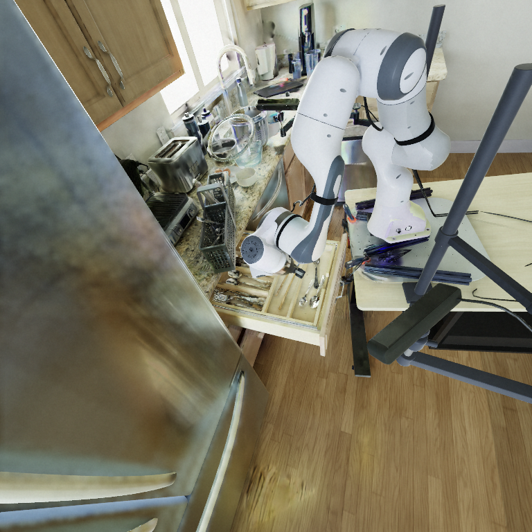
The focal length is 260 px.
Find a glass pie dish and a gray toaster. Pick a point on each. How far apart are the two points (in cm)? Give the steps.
Glass pie dish: at (229, 145), depth ≈ 135.7 cm
Gray toaster: at (181, 167), depth ≈ 129.9 cm
Offset across the image ≈ 27.0 cm
Depth offset = 135.7 - 129.9 = 5.8 cm
Straight-line distance = √(offset across the image² + depth offset²) = √(27.0² + 5.8²) = 27.6 cm
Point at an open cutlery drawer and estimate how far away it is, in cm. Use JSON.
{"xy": [301, 326], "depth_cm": 87.5}
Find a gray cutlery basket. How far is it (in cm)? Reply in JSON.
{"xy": [230, 230], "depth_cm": 100.9}
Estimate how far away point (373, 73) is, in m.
0.490
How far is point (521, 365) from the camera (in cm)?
140.3
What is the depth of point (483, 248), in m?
0.944
